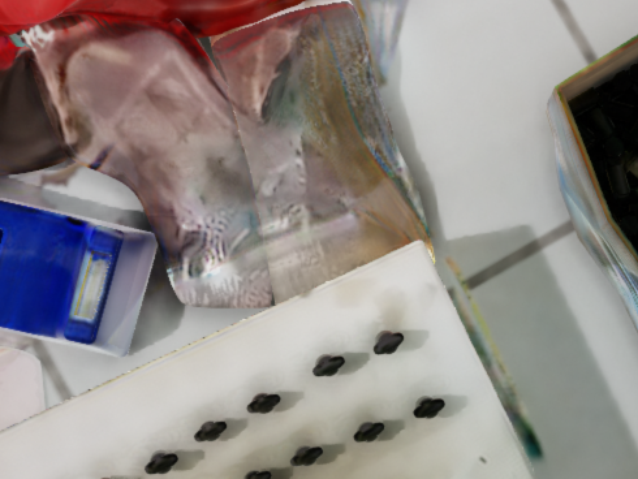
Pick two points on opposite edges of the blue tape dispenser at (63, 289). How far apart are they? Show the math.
Physical size ≈ 6.0 cm
Edge pixels: (51, 342), (80, 216)
Apparent size = sqrt((80 - 51)^2 + (342 - 216)^2) = 129 px
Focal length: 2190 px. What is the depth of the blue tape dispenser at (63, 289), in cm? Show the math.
Depth = focal length * physical size / apparent size = 2190 * 6.0 / 129 = 101.9 cm
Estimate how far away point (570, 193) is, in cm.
106.5
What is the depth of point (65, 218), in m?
1.025
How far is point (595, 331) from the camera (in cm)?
109.4
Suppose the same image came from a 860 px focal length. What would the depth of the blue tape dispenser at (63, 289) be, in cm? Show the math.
Depth = focal length * physical size / apparent size = 860 * 6.0 / 129 = 40.0 cm
